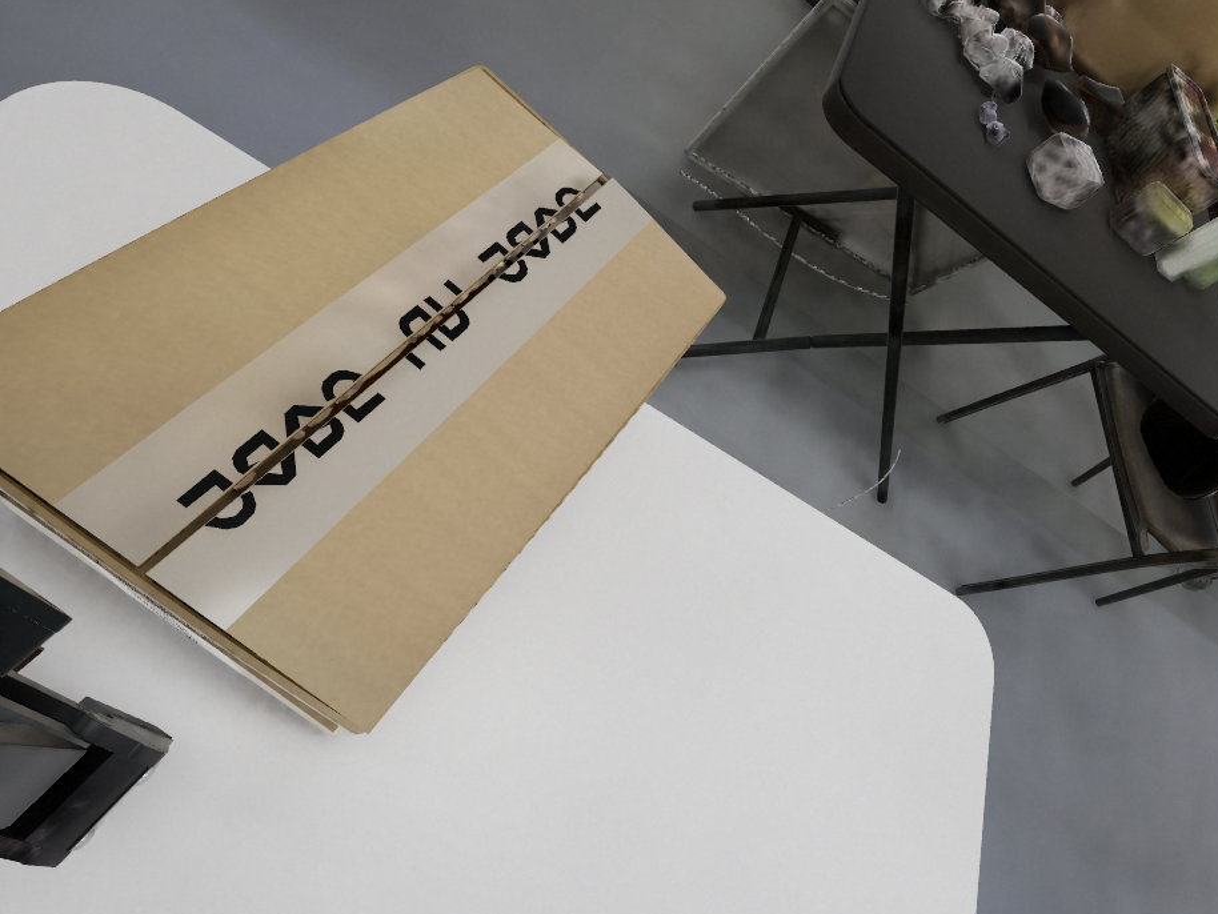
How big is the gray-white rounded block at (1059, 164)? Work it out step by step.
True size ≈ 9.4 cm
Opposite edges: (1044, 142), (1085, 201)
Apparent size = √((1085 − 1044)² + (201 − 142)²) = 72 px
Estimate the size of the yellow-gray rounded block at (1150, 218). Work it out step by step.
True size ≈ 8.5 cm
Opposite edges: (1134, 194), (1167, 243)
Apparent size = √((1167 − 1134)² + (243 − 194)²) = 59 px
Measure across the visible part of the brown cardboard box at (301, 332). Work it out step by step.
True size ≈ 14.0 cm
Opposite edges: (169, 221), (538, 531)
Apparent size = √((538 − 169)² + (531 − 221)²) = 482 px
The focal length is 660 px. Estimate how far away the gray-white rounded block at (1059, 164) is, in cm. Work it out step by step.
Depth = focal length × true size ÷ apparent size = 660 × 9.4 ÷ 72 = 86.2 cm
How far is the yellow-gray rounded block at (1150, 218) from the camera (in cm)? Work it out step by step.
Depth = focal length × true size ÷ apparent size = 660 × 8.5 ÷ 59 = 95.1 cm
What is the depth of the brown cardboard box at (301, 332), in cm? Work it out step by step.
Depth = focal length × true size ÷ apparent size = 660 × 14.0 ÷ 482 = 19.2 cm
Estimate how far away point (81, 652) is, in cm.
23.0
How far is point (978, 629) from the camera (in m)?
0.448
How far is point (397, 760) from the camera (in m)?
0.264
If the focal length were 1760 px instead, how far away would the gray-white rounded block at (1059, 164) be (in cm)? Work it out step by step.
Depth = focal length × true size ÷ apparent size = 1760 × 9.4 ÷ 72 = 229.8 cm
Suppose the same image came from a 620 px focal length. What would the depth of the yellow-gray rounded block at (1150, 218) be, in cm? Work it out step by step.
Depth = focal length × true size ÷ apparent size = 620 × 8.5 ÷ 59 = 89.3 cm
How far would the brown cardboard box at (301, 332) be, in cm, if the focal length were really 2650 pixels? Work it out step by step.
Depth = focal length × true size ÷ apparent size = 2650 × 14.0 ÷ 482 = 77.0 cm
